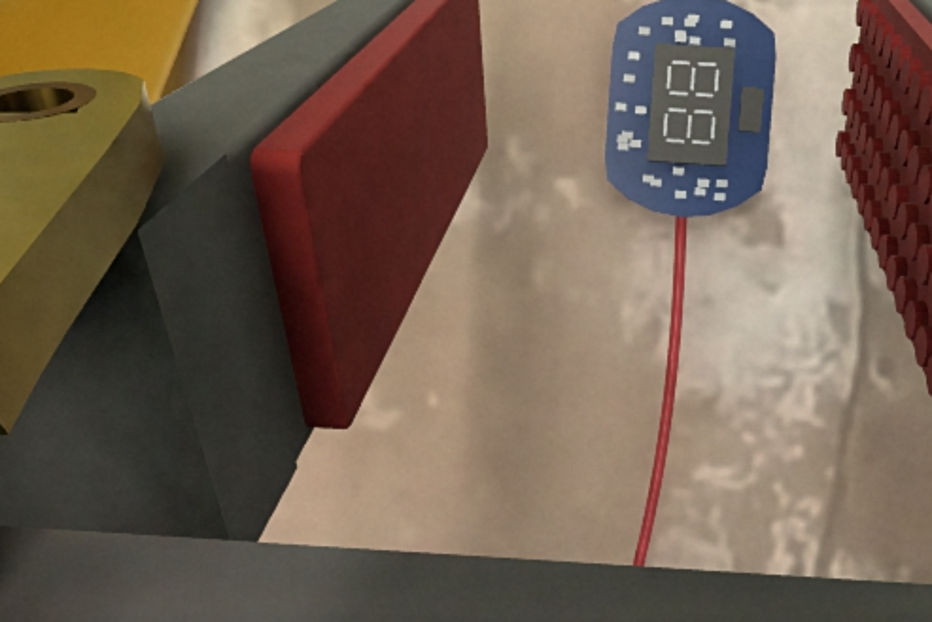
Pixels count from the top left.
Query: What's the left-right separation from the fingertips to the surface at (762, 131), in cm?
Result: 1.4 right
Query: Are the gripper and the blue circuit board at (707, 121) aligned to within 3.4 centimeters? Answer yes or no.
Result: Yes.
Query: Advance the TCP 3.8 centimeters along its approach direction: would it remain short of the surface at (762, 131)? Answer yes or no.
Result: No.
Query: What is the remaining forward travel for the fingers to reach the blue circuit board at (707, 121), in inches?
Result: 0.6
